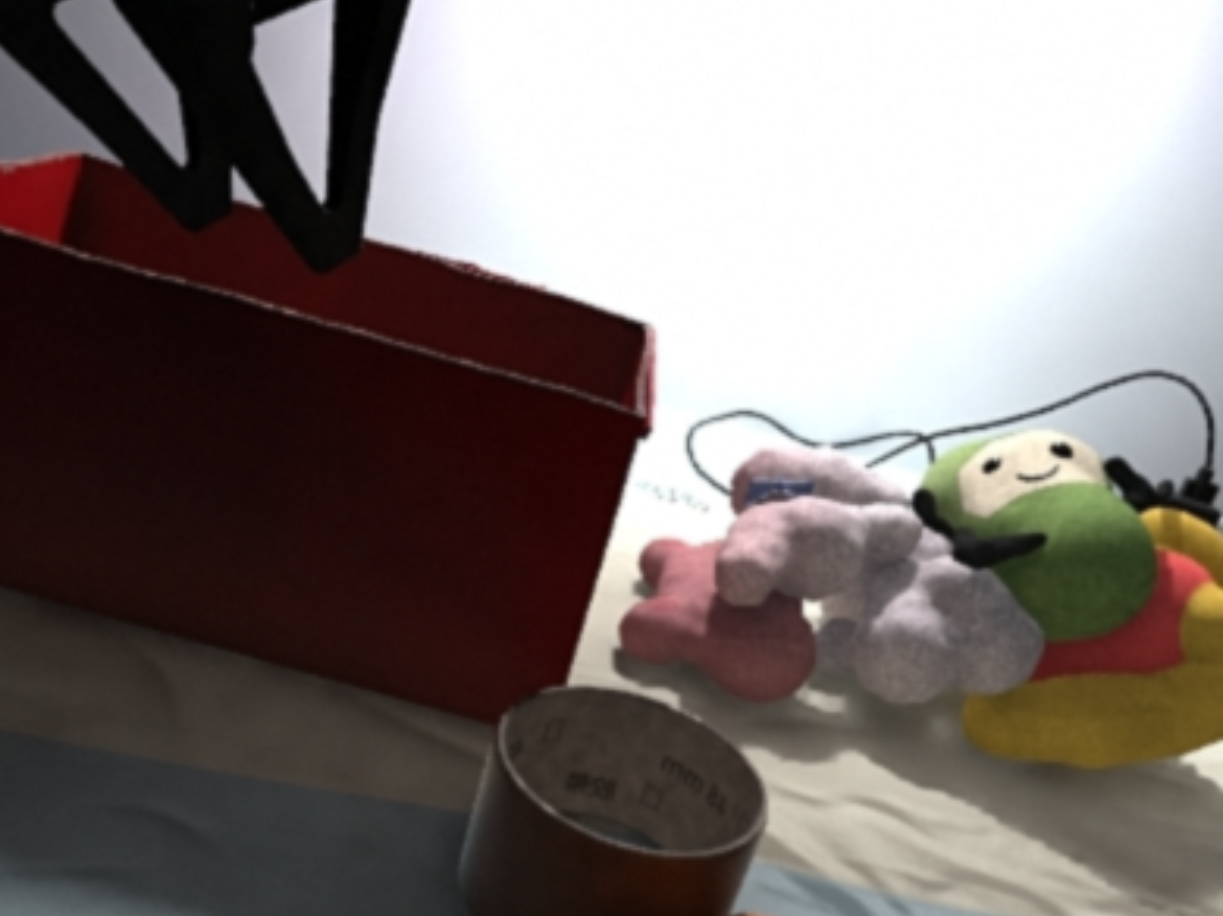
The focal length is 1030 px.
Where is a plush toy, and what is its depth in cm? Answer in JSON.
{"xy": [870, 603], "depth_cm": 45.2}
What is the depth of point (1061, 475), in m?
0.442
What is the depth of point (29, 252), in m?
0.318
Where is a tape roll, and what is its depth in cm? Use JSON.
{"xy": [553, 748], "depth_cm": 32.2}
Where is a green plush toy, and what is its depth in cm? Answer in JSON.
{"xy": [1080, 525], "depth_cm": 41.6}
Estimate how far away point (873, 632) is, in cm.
43.4
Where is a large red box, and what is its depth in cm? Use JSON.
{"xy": [437, 406], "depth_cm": 33.0}
